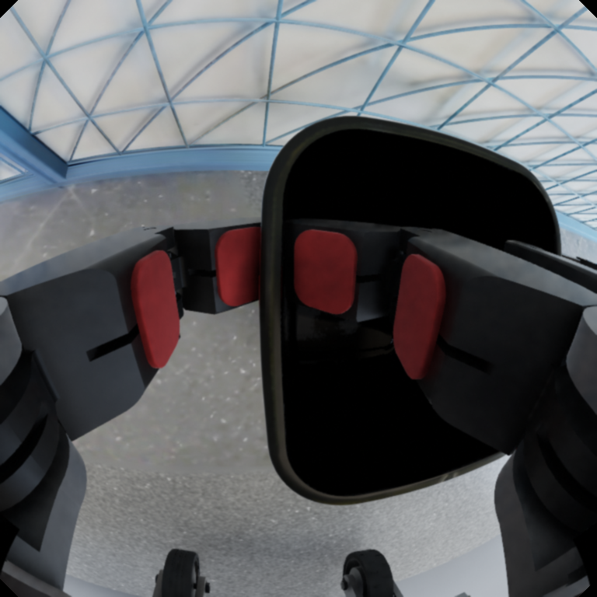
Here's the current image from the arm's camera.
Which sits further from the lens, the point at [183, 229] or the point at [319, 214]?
Measured from the camera, the farther of the point at [319, 214] and the point at [183, 229] is the point at [319, 214].
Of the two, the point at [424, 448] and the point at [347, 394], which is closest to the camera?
Between the point at [347, 394] and the point at [424, 448], the nearer to the camera turns out to be the point at [424, 448].
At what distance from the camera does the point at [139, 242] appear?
The z-distance from the camera to the point at [139, 242] is 77 millimeters.
